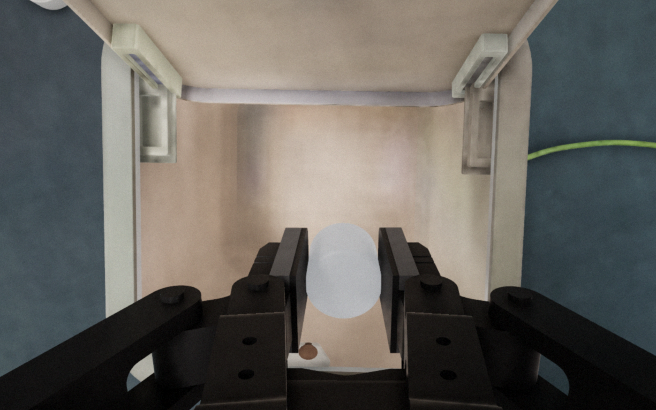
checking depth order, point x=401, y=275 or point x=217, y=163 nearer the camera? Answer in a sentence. Point x=401, y=275 is closer to the camera.
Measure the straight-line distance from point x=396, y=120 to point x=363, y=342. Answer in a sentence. The distance is about 15.3 centimeters.
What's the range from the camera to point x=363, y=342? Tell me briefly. Close to 21.2 centimeters.
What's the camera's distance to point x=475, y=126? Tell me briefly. About 16.3 centimeters from the camera.
